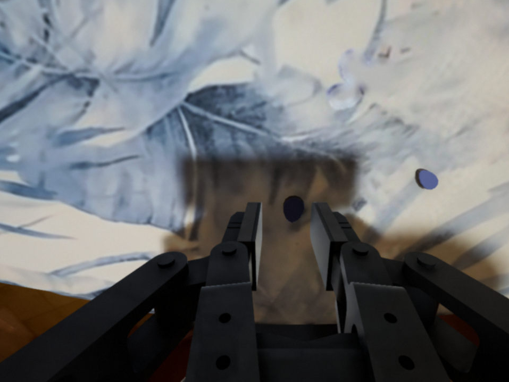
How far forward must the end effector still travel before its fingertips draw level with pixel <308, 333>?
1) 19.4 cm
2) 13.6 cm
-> 2) 13.6 cm
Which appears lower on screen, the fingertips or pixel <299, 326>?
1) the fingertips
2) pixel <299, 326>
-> 2) pixel <299, 326>
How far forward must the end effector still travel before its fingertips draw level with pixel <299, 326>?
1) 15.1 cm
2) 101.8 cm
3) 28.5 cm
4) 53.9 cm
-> 1) 15.1 cm
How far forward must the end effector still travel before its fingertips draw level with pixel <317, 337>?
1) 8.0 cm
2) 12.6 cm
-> 2) 12.6 cm
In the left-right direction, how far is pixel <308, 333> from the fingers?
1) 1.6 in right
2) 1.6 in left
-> 1) 1.6 in right
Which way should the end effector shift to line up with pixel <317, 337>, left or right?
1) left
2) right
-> 2) right
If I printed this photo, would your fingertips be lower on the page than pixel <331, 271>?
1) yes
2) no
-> 2) no
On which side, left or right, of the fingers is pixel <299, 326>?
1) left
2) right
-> 2) right
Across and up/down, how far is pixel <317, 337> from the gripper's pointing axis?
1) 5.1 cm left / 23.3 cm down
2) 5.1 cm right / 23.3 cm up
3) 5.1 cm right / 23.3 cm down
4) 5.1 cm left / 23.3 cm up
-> 3) 5.1 cm right / 23.3 cm down
